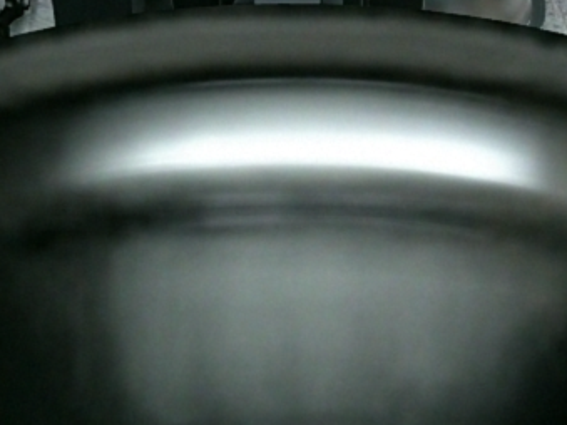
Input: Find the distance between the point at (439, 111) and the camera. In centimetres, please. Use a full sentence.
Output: The depth of the point at (439, 111) is 10.8 centimetres.
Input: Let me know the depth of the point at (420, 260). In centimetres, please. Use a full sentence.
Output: The point at (420, 260) is at a depth of 10.8 centimetres.
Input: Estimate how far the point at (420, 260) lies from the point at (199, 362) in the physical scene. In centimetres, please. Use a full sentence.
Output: The real-world distance between the point at (199, 362) and the point at (420, 260) is approximately 2.2 centimetres.
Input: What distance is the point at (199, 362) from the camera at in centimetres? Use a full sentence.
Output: The point at (199, 362) has a depth from the camera of 10.6 centimetres.
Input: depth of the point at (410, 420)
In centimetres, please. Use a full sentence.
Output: The picture puts the point at (410, 420) at a depth of 10.6 centimetres.
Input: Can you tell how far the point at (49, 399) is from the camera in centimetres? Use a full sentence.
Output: The camera is separated from the point at (49, 399) by 11.0 centimetres.
